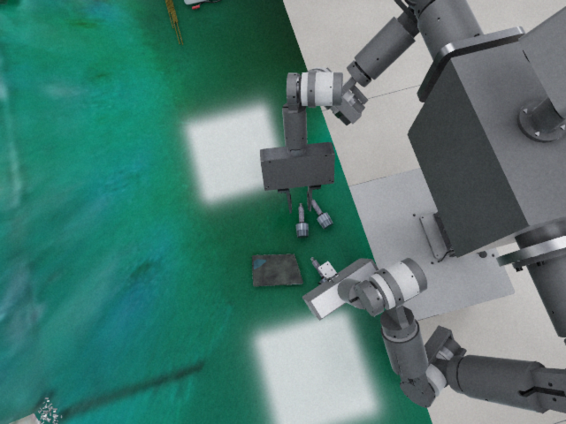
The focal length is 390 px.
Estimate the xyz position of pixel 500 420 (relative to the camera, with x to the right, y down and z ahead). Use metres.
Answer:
(0.860, 0.828, 1.534)

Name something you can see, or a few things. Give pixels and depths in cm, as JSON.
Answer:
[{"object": "dark grey rectangular slab", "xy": [278, 272], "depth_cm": 98.1}]

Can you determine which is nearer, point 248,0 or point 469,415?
point 248,0

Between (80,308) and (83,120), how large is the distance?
543 millimetres

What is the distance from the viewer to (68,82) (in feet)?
3.867

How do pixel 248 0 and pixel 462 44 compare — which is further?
pixel 248 0

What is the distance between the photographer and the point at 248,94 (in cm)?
114.8

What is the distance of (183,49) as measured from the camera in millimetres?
1203

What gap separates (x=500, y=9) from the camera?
83.37 inches

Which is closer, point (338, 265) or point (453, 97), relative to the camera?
point (453, 97)

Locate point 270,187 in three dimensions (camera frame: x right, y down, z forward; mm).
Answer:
(-28, -54, 858)

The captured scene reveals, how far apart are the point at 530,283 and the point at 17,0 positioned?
2236 mm

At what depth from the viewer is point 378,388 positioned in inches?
35.66

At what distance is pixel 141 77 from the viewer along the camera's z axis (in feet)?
3.862

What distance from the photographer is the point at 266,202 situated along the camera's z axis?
3.437ft

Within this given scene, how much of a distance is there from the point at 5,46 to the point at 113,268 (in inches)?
32.65

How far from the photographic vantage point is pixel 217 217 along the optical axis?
1.039 meters

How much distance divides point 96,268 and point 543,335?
1731 mm
